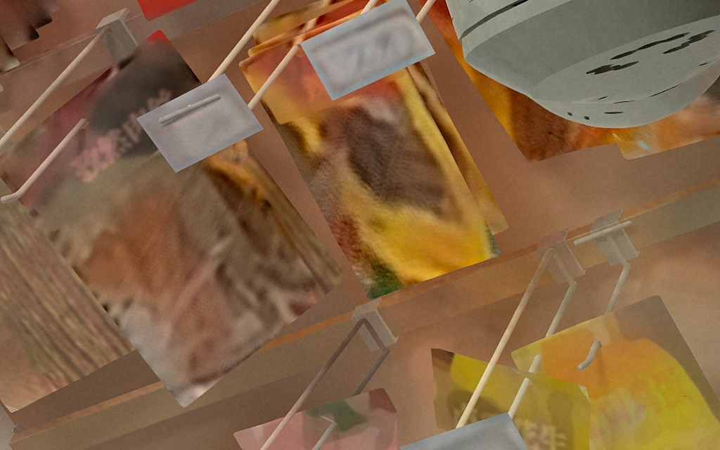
Query: Give me the depth of the surface at x=294, y=252. Roughly is fine. Write numbers in words.
Result: two hundred eighteen centimetres
Query: Tell me the distance from the viewpoint to the surface at x=216, y=316. Roughly is fine. Write numbers in words.
Result: two hundred seventeen centimetres
Query: Which is farther away in this picture, the surface at x=138, y=155 or the surface at x=470, y=53?
Result: the surface at x=138, y=155
